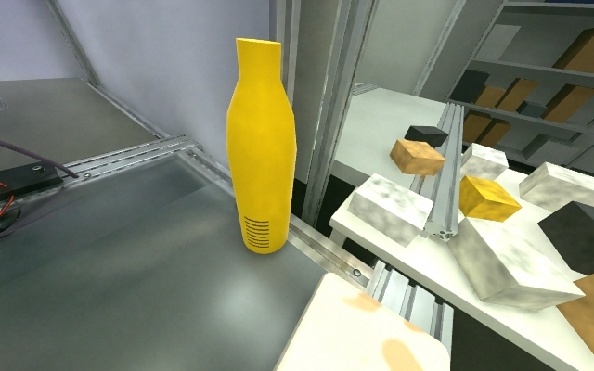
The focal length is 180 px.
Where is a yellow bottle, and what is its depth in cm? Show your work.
Position in the image: (257, 185)
Endpoints: (226, 146), (296, 146)
Size in the image = 296 - 226 = 70 px
Physical size ≈ 5.6 cm
Depth = focal length · physical size / size in the image = 180 · 5.6 / 70 = 14.4 cm
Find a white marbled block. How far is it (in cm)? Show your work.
Position in the image: (503, 249)
Endpoints: (480, 300), (535, 245)
Size in the image = √((535 - 480)² + (300 - 245)²) = 78 px
Physical size ≈ 11.9 cm
Depth = focal length · physical size / size in the image = 180 · 11.9 / 78 = 27.5 cm
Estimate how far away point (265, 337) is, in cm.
16.9
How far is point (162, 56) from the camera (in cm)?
34.4
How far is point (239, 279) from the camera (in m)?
0.20
